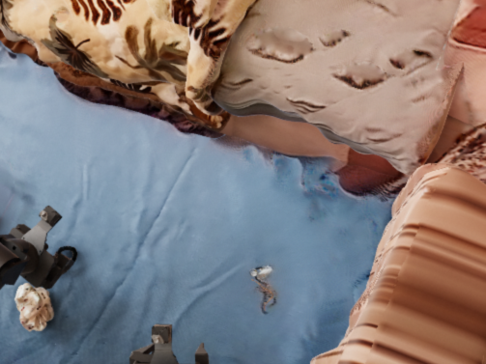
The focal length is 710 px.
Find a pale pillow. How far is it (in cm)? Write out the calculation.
Position in the image: (371, 31)
Edges: (246, 11), (457, 83)
Span in pixels = sqrt((457 - 246)**2 + (83 - 11)**2) = 223 px
Real span ~ 37.2 cm
Distance from the camera = focal length * real span / span in pixels = 710 * 37.2 / 223 = 118.4 cm
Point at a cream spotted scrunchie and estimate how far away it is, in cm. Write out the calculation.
Position in the image: (39, 308)
Edges: (18, 310), (51, 302)
Span in pixels = sqrt((51 - 18)**2 + (310 - 302)**2) = 34 px
Real span ~ 6.0 cm
Distance from the camera = focal length * real span / span in pixels = 710 * 6.0 / 34 = 125.3 cm
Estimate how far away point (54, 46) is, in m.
1.35
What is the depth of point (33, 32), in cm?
135.5
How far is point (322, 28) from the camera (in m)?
1.17
